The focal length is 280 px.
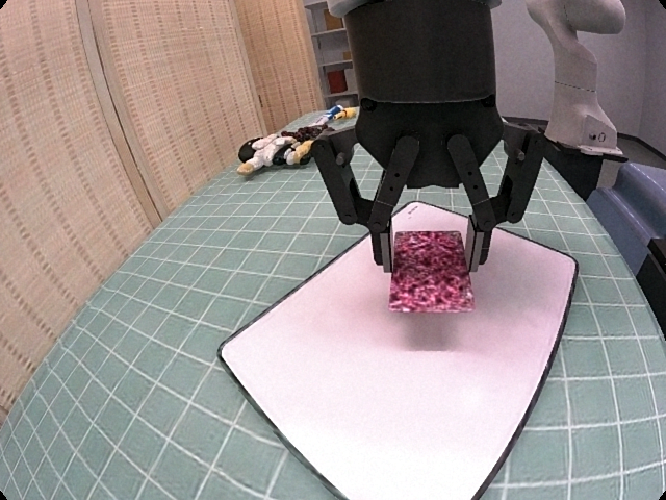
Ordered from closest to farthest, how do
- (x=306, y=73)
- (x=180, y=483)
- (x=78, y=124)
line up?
(x=180, y=483), (x=78, y=124), (x=306, y=73)

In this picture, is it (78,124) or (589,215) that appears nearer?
(589,215)

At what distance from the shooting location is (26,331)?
0.225m

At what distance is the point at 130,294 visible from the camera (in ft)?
1.033

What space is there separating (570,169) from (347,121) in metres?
0.648

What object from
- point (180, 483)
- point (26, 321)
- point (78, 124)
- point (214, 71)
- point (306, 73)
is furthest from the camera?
point (306, 73)

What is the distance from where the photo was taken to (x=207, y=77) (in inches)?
22.33

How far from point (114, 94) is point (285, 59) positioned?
877 millimetres

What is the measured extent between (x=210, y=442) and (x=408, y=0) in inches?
10.90

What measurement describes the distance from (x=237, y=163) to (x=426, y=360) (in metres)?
0.645

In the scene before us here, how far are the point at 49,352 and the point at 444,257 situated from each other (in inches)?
20.24

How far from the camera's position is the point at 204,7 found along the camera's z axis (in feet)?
1.597

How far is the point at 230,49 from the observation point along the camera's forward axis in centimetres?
62.1

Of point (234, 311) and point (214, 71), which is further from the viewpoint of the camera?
point (214, 71)

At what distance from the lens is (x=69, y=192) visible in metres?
0.302

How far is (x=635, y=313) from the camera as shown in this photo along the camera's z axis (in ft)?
0.507

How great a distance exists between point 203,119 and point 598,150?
3.065ft

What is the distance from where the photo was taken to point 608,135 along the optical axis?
39.4 cm

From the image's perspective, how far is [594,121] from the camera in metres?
0.386

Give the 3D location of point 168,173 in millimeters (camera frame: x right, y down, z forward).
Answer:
(-344, -160, 507)

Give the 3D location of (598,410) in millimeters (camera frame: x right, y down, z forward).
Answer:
(190, 115, 113)

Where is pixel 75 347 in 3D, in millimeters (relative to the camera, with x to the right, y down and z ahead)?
(-338, 128, 246)

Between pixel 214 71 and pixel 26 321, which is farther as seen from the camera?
pixel 214 71
